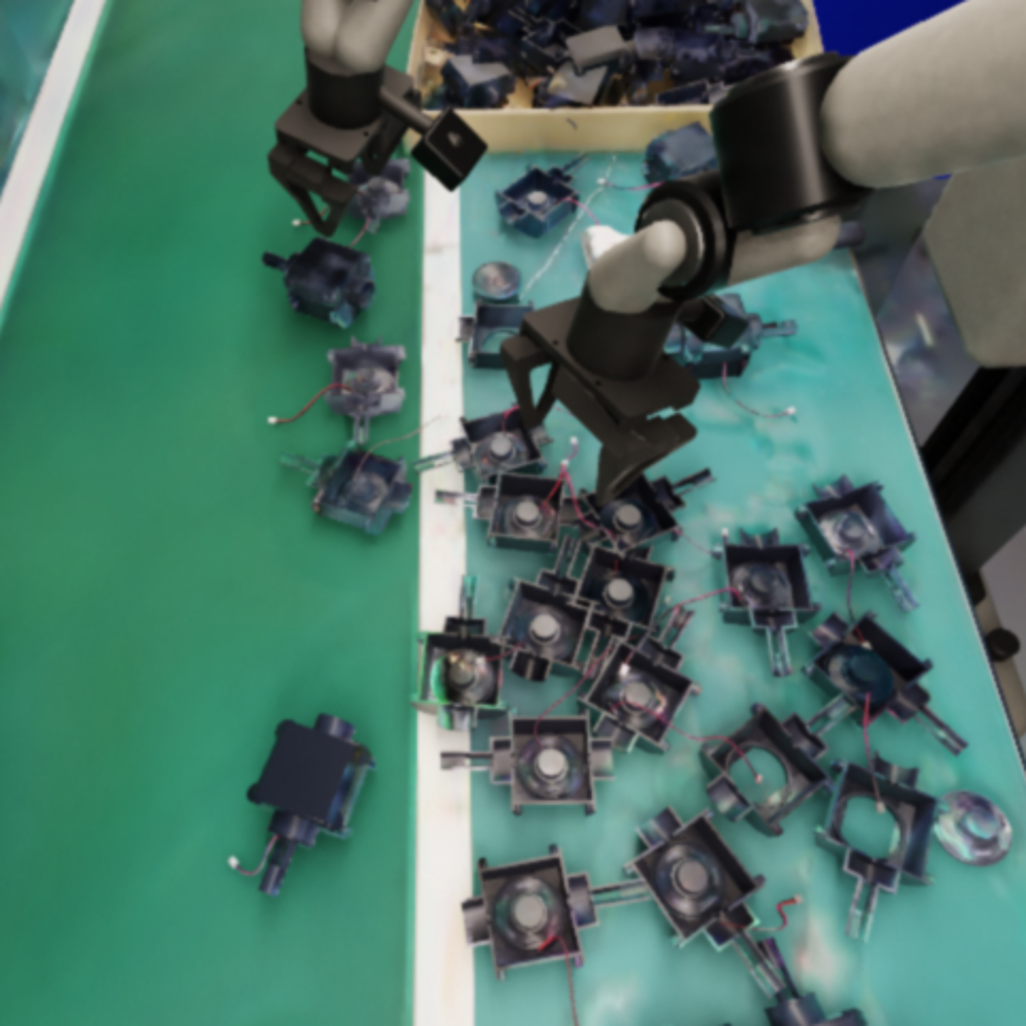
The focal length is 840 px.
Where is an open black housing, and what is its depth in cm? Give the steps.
Position in the image: (509, 501)
Opposite edges: (506, 466), (509, 549)
Size in pixels = √((509 - 506)² + (549 - 466)²) = 83 px
Actual size ≈ 7.0 cm
Depth = focal length · actual size / size in pixels = 840 · 7.0 / 83 = 70.8 cm
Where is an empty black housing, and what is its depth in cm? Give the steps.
Position in the image: (895, 792)
Opposite edges: (852, 938), (898, 766)
Size in pixels = √((898 - 852)² + (938 - 766)²) = 178 px
Actual size ≈ 11.7 cm
Depth = focal length · actual size / size in pixels = 840 · 11.7 / 178 = 55.2 cm
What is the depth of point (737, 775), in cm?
58.9
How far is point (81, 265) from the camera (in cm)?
89.6
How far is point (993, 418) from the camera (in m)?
0.892
